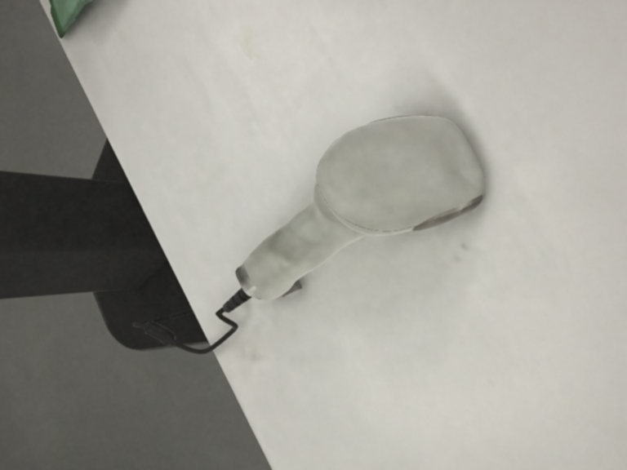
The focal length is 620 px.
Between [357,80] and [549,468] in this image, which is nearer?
[549,468]

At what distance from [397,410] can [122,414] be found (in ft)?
5.054

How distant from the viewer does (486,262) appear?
1.192 ft

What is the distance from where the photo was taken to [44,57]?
1946mm

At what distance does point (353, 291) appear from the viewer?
41.7 centimetres

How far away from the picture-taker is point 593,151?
328mm

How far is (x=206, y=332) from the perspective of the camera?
0.498 m

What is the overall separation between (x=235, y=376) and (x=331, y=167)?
0.742 feet

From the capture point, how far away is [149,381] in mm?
1688

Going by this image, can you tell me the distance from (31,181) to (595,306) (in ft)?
2.929

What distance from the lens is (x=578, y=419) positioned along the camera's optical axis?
335mm

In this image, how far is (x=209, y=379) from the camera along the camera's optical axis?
1.556m

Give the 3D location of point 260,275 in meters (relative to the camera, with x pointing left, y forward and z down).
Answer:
(0.033, 0.391, 0.026)

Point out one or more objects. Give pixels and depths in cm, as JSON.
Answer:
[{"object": "light grey barcode scanner", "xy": [391, 169], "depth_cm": 32.8}]

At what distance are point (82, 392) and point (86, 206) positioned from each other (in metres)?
1.035

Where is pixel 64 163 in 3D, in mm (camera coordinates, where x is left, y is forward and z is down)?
(762, 1895, -219)

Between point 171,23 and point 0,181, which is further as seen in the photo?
point 0,181
